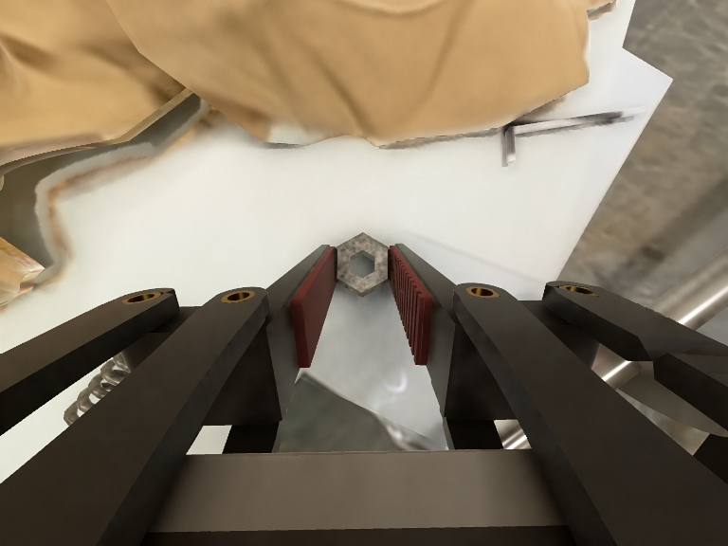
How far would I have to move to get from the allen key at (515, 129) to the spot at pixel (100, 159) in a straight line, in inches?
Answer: 10 inches
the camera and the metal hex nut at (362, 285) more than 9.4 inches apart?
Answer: No
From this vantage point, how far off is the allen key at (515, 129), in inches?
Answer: 5 inches
